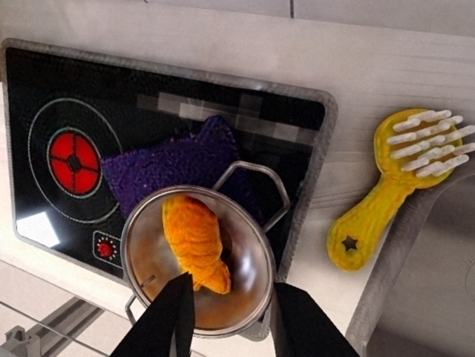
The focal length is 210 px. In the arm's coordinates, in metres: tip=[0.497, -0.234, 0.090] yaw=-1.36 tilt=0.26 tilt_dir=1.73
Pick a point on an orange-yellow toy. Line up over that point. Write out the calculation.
Orange-yellow toy: at (185, 231)
Where the gripper would land: (256, 237)
Error right in the image ≈ -0.033 m
Error up in the image ≈ 0.011 m
Image right, in the arm's axes = (cos(yaw), sin(yaw)) = (cos(-1.36), sin(-1.36)) = (0.209, -0.978)
Image up, in the arm's axes = (-sin(yaw), cos(yaw)) = (0.978, 0.209)
Move = error right * image right + error up * image up = -0.033 * (0.209, -0.978) + 0.011 * (0.978, 0.209) = (0.004, 0.035) m
Goal = tip + move = (0.497, -0.234) + (0.004, 0.035) = (0.501, -0.199) m
Distance to move = sqrt(0.004^2 + 0.035^2) = 0.035 m
Lined up before the move (within 0.02 m)? 0.035 >= 0.02, so no
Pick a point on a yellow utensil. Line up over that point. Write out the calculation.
Yellow utensil: at (421, 162)
Where the gripper would land: (256, 237)
Error right in the image ≈ 0.075 m
Error up in the image ≈ 0.047 m
Image right, in the arm's axes = (cos(yaw), sin(yaw)) = (cos(-1.36), sin(-1.36)) = (0.209, -0.978)
Image up, in the arm's axes = (-sin(yaw), cos(yaw)) = (0.978, 0.209)
Move = error right * image right + error up * image up = 0.075 * (0.209, -0.978) + 0.047 * (0.978, 0.209) = (0.062, -0.064) m
Goal = tip + move = (0.497, -0.234) + (0.062, -0.064) = (0.559, -0.298) m
Distance to move = sqrt(0.062^2 + (-0.064)^2) = 0.089 m
Lined up before the move (within 0.02 m)? 0.089 >= 0.02, so no
